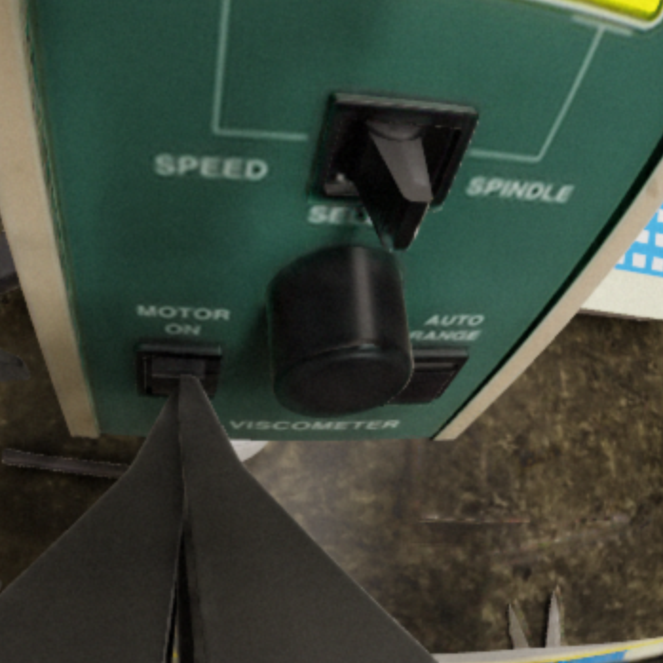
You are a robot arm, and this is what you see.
Looking at this photo, what's the depth of the point at <8, 346> in millimetres?
338 mm
How far does the camera sit from the point at <498, 428> in millimetres?
402 mm
So how far away from us is the point at <209, 597> in this picture in millimetres?
50 mm
